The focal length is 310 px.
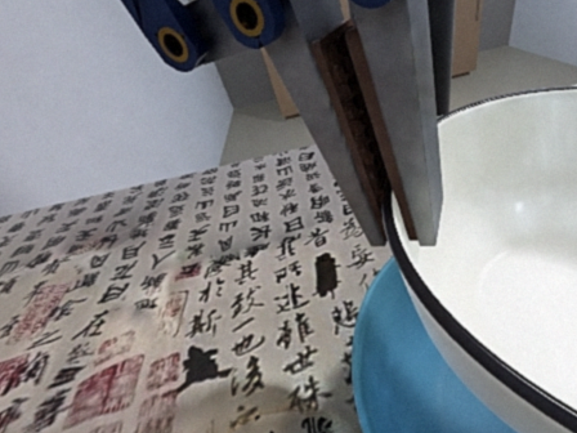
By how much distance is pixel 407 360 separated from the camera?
0.151 m

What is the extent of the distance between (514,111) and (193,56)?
0.331 ft

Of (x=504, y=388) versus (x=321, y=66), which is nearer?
(x=504, y=388)

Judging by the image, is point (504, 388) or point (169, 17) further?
point (169, 17)

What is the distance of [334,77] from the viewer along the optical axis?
0.202 feet

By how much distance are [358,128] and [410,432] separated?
0.452 ft

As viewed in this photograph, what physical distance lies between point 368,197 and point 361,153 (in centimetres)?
1.2

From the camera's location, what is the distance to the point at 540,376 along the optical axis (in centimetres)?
7.0

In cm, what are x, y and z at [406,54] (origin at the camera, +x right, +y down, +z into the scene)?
(2.1, -2.8, 5.0)

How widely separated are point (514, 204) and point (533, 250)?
2.0 centimetres

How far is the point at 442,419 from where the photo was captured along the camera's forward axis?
0.451 feet

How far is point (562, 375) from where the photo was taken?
68 mm

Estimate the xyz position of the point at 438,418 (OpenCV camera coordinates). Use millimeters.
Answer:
(78, 101, 138)

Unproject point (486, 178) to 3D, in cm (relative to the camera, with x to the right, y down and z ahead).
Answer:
(7.9, -1.5, 10.5)

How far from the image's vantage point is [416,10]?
0.051 m

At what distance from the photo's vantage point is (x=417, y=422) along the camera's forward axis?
0.440 feet

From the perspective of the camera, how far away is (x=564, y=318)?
0.078m

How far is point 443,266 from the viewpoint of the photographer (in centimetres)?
9.6

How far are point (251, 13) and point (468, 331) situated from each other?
6.4 centimetres
